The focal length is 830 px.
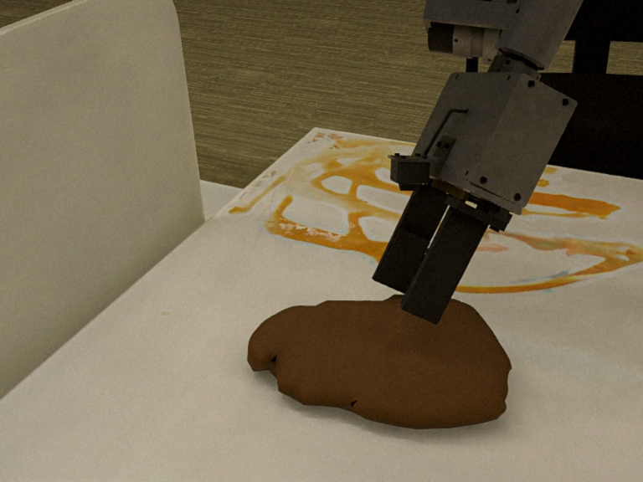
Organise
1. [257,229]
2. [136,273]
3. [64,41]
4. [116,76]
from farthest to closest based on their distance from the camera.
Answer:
[257,229] > [136,273] > [116,76] > [64,41]

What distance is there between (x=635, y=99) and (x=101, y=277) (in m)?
1.30

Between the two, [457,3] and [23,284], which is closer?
[23,284]

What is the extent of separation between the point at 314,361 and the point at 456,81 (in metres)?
0.24

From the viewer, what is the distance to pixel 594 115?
5.390 feet

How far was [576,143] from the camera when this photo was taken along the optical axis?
5.029 ft

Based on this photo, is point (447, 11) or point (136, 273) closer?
point (136, 273)

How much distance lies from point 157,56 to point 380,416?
15.02 inches

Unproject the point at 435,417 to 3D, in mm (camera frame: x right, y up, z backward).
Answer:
(79, -122, -578)

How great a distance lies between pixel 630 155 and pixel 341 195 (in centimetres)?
79.1

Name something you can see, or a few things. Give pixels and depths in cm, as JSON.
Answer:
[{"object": "orange swirls", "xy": [622, 252], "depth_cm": 78.1}]

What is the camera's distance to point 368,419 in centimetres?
60.1

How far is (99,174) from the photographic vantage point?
711mm

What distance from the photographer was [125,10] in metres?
0.70

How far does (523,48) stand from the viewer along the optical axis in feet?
1.91

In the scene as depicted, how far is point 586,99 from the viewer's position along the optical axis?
5.594 ft

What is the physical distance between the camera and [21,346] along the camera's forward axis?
67.0cm

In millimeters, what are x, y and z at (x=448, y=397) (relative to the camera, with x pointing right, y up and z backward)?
(88, -109, -578)
